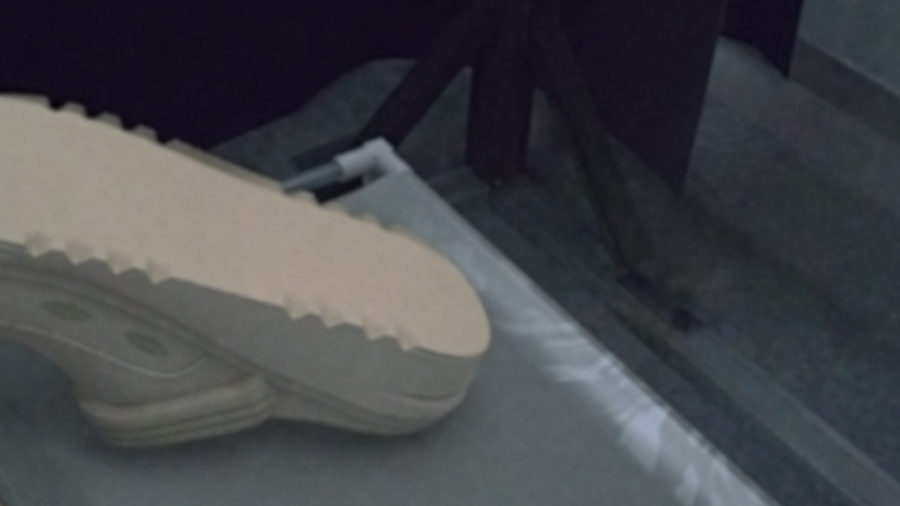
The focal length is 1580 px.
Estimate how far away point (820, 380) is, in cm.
189.3
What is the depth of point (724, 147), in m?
2.291
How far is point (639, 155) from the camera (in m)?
1.985
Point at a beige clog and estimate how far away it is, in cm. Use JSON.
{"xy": [383, 347], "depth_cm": 63.2}
